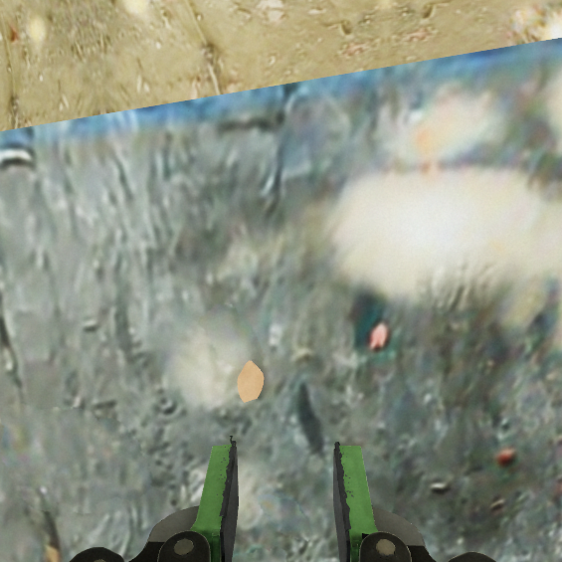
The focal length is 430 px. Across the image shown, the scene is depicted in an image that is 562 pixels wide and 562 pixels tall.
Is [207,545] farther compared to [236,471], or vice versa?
[236,471]

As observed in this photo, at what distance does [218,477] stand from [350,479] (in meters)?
0.039

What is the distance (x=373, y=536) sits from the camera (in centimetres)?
10.5

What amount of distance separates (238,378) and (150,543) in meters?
0.079

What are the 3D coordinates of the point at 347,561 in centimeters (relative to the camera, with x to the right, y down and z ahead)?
(1.7, 7.2, 11.0)

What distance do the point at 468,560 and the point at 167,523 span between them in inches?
2.93

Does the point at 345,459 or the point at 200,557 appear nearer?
the point at 200,557

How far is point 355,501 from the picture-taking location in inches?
4.75

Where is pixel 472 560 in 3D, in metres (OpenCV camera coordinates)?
(0.043, 0.064, 0.098)

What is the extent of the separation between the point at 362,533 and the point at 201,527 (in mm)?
41

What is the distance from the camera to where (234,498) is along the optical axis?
13.6 centimetres

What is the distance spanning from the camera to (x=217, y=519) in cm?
11.3

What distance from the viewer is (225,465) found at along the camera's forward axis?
13.6cm

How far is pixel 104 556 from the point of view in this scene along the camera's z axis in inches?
3.95

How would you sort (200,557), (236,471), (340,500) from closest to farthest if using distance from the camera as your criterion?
(200,557), (340,500), (236,471)

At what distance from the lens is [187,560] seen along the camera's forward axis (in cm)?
9.9

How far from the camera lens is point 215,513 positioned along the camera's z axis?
115 mm
